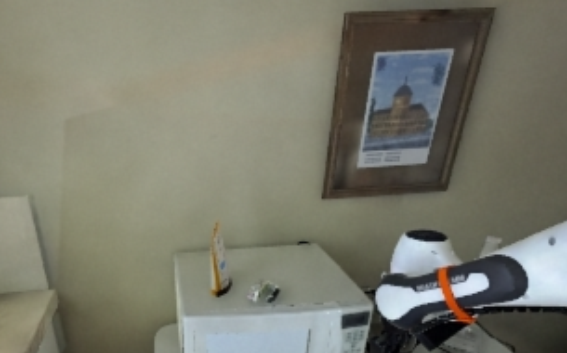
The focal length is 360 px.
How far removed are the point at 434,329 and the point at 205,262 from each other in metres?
0.672

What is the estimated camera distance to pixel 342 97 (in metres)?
1.282

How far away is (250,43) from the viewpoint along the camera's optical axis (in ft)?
3.742

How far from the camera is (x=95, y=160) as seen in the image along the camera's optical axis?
103.5cm

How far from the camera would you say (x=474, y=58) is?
1412mm

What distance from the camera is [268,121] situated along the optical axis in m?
1.222

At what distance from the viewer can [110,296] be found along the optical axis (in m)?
1.157

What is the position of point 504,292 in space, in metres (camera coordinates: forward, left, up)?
(0.548, -0.258, -0.161)

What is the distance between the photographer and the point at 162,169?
44.30 inches

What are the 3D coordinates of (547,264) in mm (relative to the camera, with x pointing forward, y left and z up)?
(535, -291, -119)

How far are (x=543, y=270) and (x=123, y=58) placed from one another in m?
1.021

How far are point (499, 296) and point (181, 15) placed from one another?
0.975 m

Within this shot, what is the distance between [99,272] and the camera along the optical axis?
3.675 feet

